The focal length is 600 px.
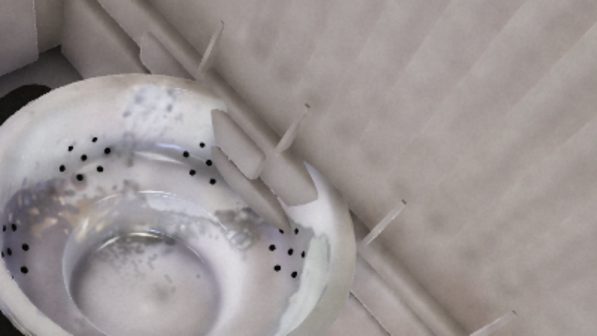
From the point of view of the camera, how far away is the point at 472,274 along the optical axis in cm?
15.8

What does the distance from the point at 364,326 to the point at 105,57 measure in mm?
134

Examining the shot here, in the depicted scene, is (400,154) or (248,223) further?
(248,223)

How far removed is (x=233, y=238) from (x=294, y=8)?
75 millimetres

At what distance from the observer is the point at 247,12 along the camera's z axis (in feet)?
0.55

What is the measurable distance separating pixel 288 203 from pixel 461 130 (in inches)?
2.62

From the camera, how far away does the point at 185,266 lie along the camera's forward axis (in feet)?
0.66

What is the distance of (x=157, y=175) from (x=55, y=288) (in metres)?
0.05

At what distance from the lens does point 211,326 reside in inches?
7.41

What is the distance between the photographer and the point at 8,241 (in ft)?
0.51

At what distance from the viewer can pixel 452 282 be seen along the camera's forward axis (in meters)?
0.16

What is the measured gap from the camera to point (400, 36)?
140 mm

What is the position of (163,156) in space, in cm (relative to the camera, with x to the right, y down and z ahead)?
(-4.6, -0.4, 20.0)

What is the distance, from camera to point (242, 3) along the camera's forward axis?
168 mm

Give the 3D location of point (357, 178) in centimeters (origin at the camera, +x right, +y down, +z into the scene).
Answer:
(1.6, 0.3, 17.1)
